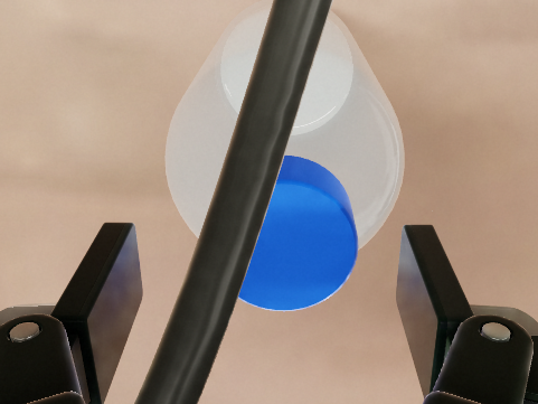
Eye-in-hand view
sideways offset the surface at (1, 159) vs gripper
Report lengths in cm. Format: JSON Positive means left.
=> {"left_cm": 16.6}
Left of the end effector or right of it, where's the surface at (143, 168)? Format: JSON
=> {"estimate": "left"}
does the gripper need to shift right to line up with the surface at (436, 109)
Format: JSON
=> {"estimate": true}
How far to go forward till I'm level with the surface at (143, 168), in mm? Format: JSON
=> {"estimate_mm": 207}
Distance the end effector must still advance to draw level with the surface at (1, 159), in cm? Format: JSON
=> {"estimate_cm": 20.8}
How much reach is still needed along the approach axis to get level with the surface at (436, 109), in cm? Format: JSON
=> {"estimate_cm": 20.7}
